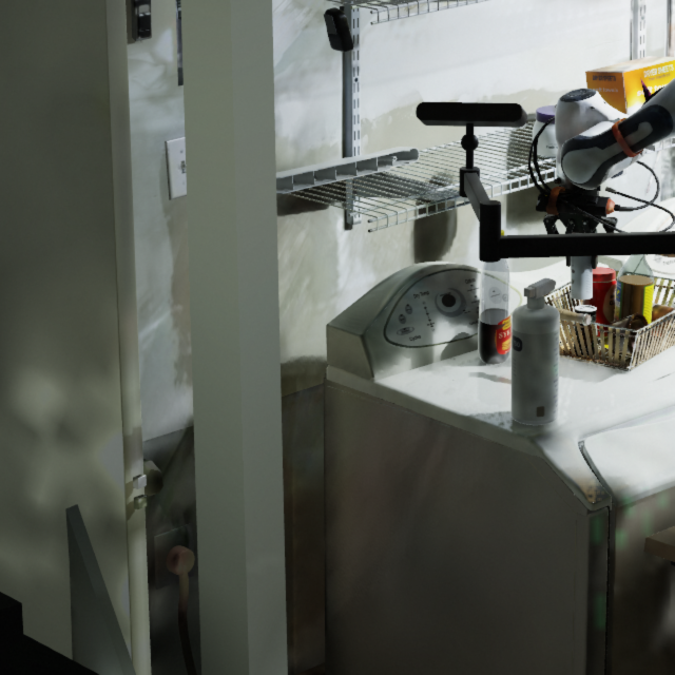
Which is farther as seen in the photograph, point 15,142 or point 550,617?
point 550,617

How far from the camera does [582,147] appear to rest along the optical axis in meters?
4.519

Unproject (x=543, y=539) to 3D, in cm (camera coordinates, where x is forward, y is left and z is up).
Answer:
(441.8, -35.8, -35.0)

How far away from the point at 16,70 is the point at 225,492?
853mm

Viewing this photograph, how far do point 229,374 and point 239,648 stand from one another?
0.346 m

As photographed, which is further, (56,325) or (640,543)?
(640,543)

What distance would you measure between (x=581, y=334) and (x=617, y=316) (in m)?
0.143

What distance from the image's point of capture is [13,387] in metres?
3.760

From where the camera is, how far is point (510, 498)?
4.459m

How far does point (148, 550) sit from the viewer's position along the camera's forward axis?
484.6 centimetres

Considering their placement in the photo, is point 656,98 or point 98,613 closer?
point 98,613

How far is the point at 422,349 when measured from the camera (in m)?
4.771

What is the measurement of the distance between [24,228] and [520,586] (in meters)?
1.280

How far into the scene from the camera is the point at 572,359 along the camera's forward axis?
4783 mm

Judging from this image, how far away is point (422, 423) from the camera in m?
4.600

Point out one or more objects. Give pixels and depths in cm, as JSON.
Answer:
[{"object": "basket", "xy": [630, 366], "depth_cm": 470.4}, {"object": "white spray bottle", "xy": [529, 336], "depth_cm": 440.1}]

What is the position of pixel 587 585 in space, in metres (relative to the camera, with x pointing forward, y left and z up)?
(4.362, -0.429, -0.425)

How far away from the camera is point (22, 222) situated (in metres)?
3.659
